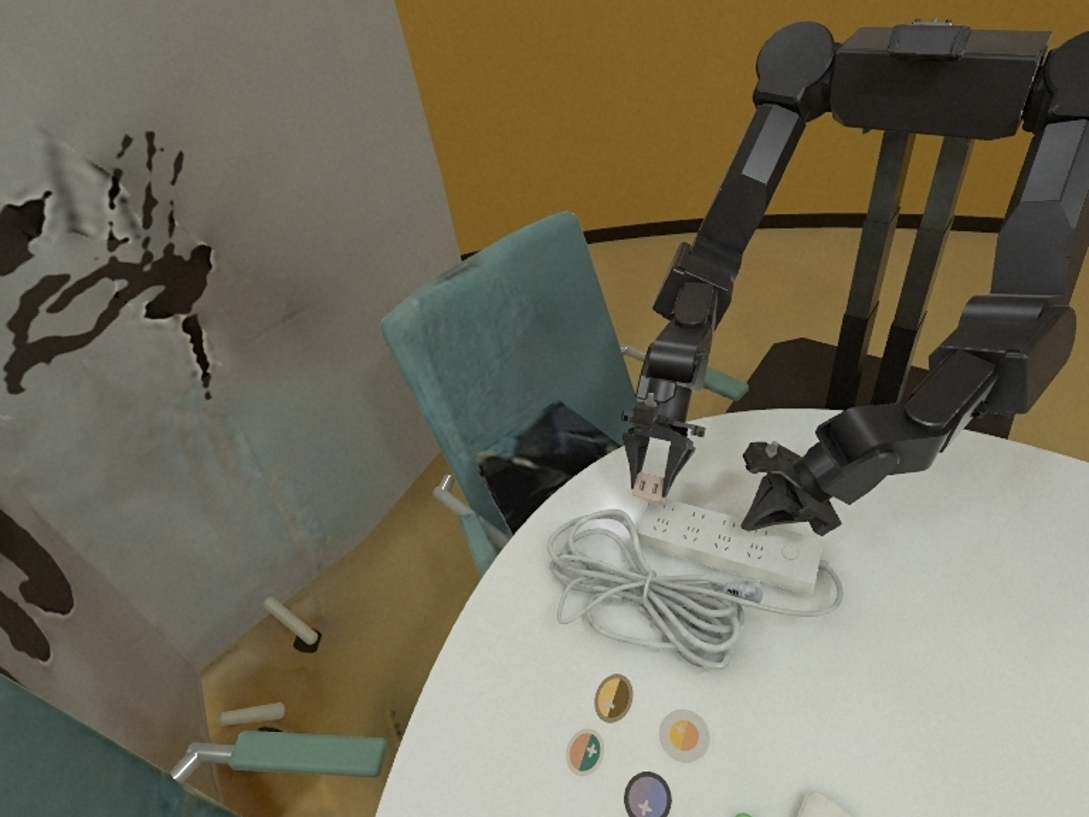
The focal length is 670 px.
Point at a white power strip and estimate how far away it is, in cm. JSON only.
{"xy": [723, 534], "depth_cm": 86.9}
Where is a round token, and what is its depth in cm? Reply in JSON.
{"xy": [580, 745], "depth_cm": 73.0}
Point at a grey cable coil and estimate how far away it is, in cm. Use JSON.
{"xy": [633, 583], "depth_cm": 81.9}
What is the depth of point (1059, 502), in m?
0.870
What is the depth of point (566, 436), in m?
1.240
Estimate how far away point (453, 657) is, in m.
0.828
